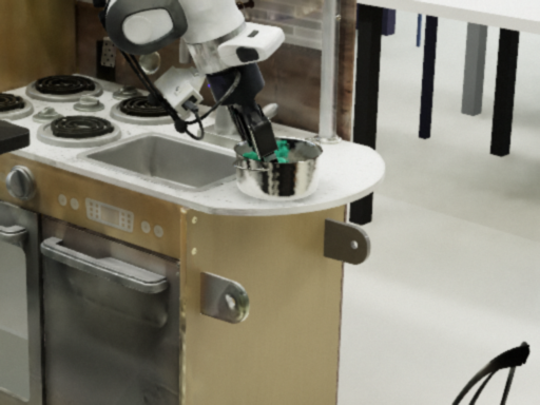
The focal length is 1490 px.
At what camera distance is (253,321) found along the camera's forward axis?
7.548ft

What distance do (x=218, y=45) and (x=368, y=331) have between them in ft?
3.878

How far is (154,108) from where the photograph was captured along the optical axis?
2.483 m

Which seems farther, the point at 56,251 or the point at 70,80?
the point at 70,80

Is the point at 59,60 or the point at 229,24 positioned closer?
the point at 229,24

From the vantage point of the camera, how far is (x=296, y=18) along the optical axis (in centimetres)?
236.5

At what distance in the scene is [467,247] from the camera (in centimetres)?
353.0

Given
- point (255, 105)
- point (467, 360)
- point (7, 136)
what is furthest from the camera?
point (467, 360)

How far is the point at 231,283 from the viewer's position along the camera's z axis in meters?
2.131

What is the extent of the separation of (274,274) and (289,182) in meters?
0.263

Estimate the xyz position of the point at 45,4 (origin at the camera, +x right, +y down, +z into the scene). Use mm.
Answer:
(-399, -352, 2648)

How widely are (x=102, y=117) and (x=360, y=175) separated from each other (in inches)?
19.52

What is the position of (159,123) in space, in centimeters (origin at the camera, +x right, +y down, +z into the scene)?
(-18.2, -13.0, 245.0)

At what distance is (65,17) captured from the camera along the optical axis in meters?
2.694

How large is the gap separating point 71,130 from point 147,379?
414 mm

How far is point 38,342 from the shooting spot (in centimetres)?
240.0

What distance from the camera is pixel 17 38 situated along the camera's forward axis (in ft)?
8.572
